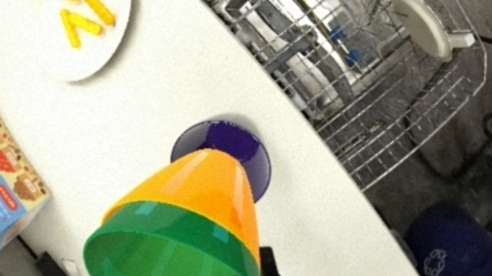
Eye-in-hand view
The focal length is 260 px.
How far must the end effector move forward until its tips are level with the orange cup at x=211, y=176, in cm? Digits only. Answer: 1.2
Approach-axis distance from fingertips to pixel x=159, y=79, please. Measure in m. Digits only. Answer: 0.162
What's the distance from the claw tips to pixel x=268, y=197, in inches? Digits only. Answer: 6.9
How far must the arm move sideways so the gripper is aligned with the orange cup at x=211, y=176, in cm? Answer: left by 2.0
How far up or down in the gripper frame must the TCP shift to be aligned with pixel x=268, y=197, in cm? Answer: down by 3.6
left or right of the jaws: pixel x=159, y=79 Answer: left
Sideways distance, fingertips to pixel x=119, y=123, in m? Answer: left by 0.144
